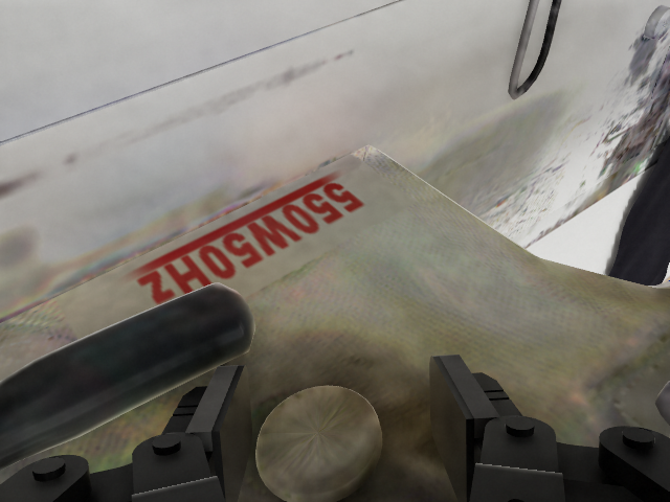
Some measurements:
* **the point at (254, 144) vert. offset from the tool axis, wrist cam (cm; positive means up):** +6.1
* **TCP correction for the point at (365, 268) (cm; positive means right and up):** [+1.1, +2.0]
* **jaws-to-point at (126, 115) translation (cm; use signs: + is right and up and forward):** [-6.6, +7.1, +6.0]
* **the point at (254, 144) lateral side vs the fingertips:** left
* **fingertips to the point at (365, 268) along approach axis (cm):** 6.5
